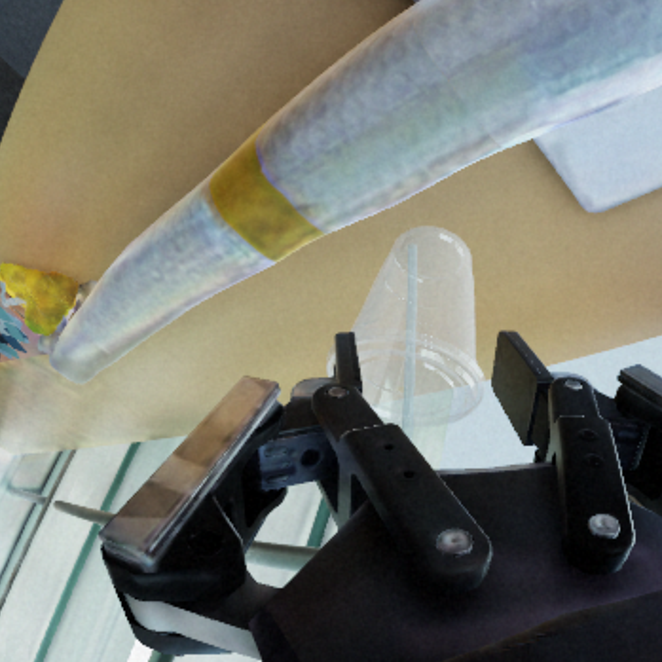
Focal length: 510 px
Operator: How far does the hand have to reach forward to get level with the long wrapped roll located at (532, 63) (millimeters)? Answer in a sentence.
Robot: The long wrapped roll lies ahead of the gripper tips, along the gripper axis, by 25 mm.
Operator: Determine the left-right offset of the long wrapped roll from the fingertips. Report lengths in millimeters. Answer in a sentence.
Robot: Measured left/right from the fingertips, the long wrapped roll sits 39 mm to the right.
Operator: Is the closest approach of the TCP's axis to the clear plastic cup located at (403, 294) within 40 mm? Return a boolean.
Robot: true
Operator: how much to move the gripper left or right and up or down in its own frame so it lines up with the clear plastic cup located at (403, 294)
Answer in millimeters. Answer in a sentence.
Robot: To line the gripper up with the clear plastic cup located at (403, 294) in its own frame, it should move 8 mm to the right and 19 mm down.
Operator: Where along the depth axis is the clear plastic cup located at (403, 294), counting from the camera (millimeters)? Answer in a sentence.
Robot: From the viewpoint of this photo, the clear plastic cup located at (403, 294) is 288 mm away.
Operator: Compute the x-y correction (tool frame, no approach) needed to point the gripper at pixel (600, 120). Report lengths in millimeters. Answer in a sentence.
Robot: To point right at pixel (600, 120), I need to shift 106 mm to the right and 86 mm up.
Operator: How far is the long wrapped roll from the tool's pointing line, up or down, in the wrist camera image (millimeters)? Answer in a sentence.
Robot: The vertical component of the long wrapped roll's offset from the gripper axis, in the wrist image, is 101 mm up.
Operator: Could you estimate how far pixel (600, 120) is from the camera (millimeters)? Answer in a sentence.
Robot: The camera sees pixel (600, 120) at a depth of 226 mm.
